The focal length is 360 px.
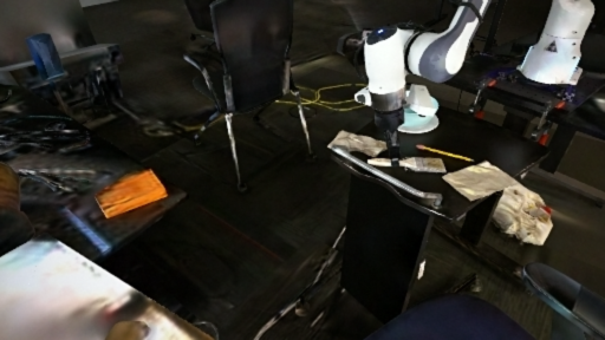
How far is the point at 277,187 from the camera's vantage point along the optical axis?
2.01 m

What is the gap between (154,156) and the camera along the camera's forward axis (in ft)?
7.45

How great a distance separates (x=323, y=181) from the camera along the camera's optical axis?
205.1 centimetres

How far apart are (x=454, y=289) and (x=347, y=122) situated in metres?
1.50

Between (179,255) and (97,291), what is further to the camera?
(179,255)

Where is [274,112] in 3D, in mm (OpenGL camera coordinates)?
(-213, 439, -2723)

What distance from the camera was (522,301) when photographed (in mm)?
1425

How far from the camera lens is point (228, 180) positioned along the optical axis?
2069 mm

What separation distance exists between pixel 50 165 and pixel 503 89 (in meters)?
1.58

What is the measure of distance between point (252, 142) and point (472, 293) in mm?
1555

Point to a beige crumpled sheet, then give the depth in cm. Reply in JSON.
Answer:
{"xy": [349, 138], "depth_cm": 108.8}

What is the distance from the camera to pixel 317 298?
1447 mm

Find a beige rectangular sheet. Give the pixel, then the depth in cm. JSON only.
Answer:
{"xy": [469, 181], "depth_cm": 92.4}

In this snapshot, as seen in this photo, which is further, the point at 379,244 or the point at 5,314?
the point at 379,244

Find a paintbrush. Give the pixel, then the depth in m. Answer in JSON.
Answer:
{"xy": [437, 163], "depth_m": 0.975}

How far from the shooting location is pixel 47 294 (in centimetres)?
62.4

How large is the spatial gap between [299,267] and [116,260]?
83.1cm

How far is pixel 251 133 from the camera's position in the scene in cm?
247.7

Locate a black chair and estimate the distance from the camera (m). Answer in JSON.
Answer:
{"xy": [241, 91], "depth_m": 1.844}

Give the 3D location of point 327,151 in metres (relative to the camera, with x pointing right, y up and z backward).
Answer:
(0.164, 0.118, -2.292)

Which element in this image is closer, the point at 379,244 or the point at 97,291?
the point at 97,291
